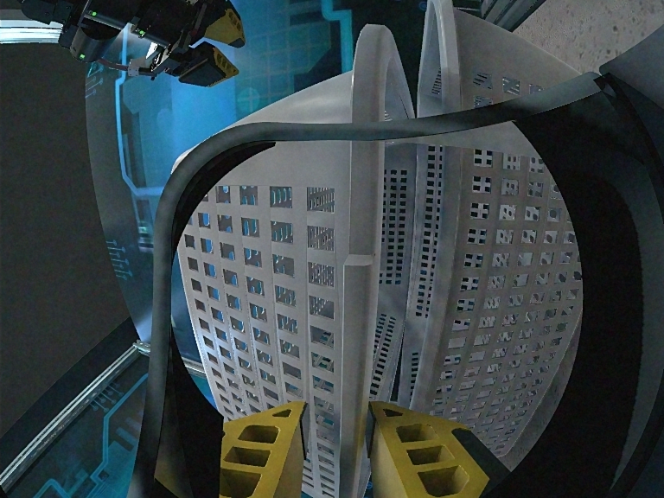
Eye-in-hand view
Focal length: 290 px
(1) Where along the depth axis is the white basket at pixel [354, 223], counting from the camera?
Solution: 2.3 inches
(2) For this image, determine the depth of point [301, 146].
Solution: 2.9 inches
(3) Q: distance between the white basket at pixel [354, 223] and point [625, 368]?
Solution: 2.0 inches
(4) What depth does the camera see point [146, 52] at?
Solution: 16.7 inches
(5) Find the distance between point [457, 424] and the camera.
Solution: 2.7 inches
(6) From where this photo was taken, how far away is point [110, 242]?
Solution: 26.0 inches
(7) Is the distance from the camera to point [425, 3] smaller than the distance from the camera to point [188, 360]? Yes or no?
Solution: yes
